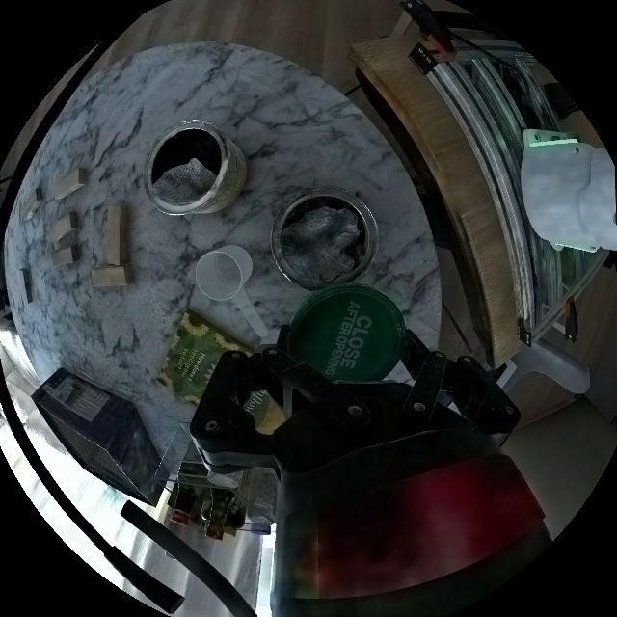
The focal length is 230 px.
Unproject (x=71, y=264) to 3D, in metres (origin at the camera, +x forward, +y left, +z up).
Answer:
(0.229, 0.378, 0.070)

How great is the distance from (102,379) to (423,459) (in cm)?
52.1

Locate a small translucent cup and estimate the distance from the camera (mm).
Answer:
(221, 281), 245 mm

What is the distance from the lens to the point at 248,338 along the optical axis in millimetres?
277

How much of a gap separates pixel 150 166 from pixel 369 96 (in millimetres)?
319

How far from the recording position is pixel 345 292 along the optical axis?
14.8 cm

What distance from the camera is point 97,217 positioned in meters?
0.208

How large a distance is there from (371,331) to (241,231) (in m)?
0.165

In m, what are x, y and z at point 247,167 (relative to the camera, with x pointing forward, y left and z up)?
(0.202, 0.063, 0.144)

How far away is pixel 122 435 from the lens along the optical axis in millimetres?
279

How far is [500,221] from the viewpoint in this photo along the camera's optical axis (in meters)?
0.238

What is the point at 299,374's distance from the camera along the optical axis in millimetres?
94

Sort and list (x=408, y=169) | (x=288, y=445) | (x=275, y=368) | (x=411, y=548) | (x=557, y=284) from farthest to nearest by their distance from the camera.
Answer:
(x=408, y=169), (x=557, y=284), (x=275, y=368), (x=288, y=445), (x=411, y=548)

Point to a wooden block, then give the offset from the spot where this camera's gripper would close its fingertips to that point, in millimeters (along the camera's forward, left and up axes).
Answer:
(68, 252), offset (31, 385, 101)

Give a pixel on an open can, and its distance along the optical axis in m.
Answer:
(187, 152), 0.167 m

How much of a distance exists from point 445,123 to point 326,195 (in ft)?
0.740

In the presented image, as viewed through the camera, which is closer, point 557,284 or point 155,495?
point 557,284

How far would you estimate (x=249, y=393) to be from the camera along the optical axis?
0.385 ft

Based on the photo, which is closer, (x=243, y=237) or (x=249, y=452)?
(x=249, y=452)

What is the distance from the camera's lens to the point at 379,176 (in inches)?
8.15

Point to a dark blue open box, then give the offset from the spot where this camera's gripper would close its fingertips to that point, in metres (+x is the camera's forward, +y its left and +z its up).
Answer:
[126,446], offset (0.109, 0.366, -0.240)
